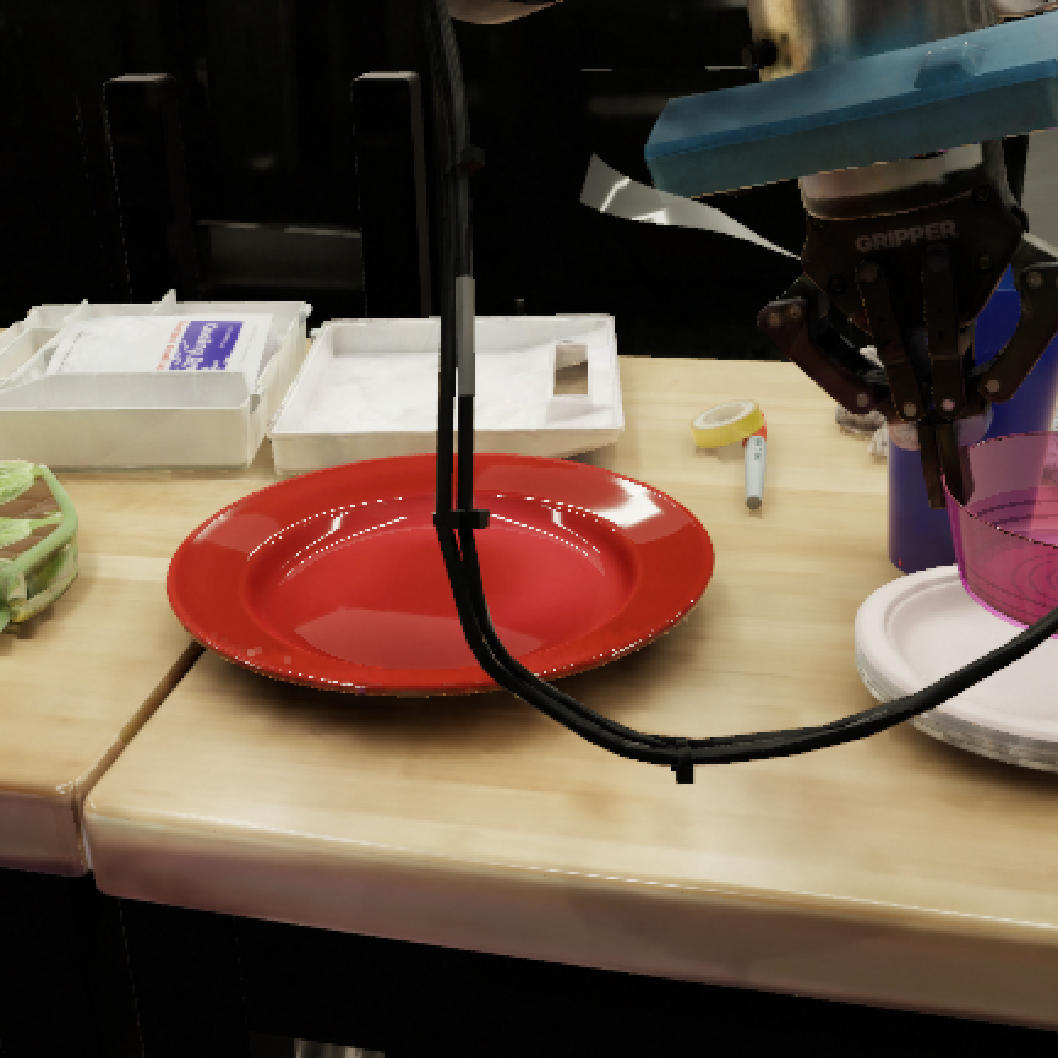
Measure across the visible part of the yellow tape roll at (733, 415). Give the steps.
Real size ~ 4.2 cm
Edge pixels: (693, 435), (761, 412)
Size in the image = sqrt((761 - 693)**2 + (435 - 412)**2) = 72 px
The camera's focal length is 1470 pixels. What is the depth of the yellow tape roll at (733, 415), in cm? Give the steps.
Depth = focal length * real size / size in the image = 1470 * 4.2 / 72 = 85.8 cm
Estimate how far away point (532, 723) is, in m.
0.610
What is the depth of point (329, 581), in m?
0.730
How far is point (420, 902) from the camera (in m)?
0.541
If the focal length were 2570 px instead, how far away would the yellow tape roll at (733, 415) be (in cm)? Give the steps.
Depth = focal length * real size / size in the image = 2570 * 4.2 / 72 = 149.9 cm
